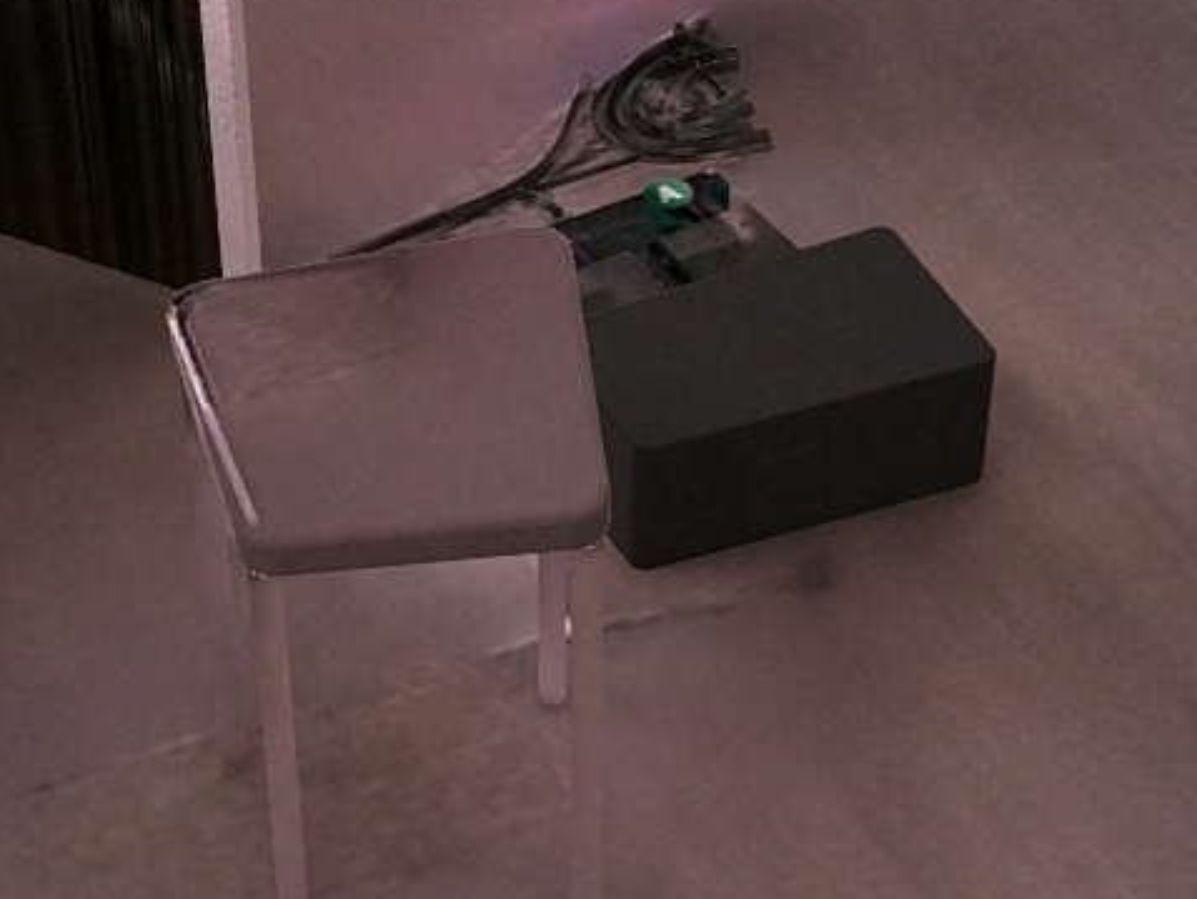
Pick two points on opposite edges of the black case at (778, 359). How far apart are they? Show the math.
Real size ≈ 21.7 cm
Edge pixels: (753, 263), (822, 522)
Size in the image = √((822 − 753)² + (522 − 263)²) = 268 px
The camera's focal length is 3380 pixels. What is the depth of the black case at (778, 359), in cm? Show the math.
Distance from the camera = focal length × real size / size in the image = 3380 × 21.7 / 268 = 273.7 cm
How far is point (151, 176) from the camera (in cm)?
284.0
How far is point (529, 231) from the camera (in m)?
2.247
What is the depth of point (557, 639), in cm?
249.1
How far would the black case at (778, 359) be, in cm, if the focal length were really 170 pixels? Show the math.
Distance from the camera = focal length × real size / size in the image = 170 × 21.7 / 268 = 13.8 cm
